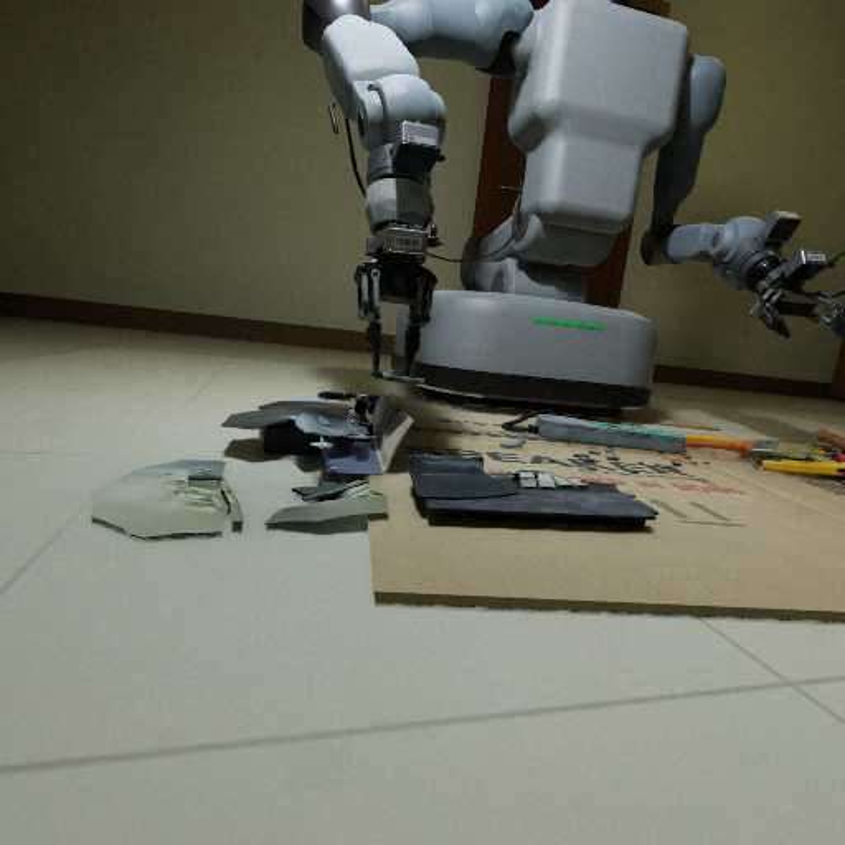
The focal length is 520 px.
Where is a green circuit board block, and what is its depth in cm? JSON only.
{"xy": [656, 439], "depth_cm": 82.1}
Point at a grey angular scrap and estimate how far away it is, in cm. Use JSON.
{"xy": [355, 502], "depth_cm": 41.8}
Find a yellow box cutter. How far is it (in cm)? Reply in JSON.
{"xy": [809, 467], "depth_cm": 75.4}
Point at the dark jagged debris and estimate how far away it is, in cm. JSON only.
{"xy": [490, 495], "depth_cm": 44.2}
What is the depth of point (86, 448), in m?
0.535
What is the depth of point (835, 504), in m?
0.624
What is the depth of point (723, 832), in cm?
17.7
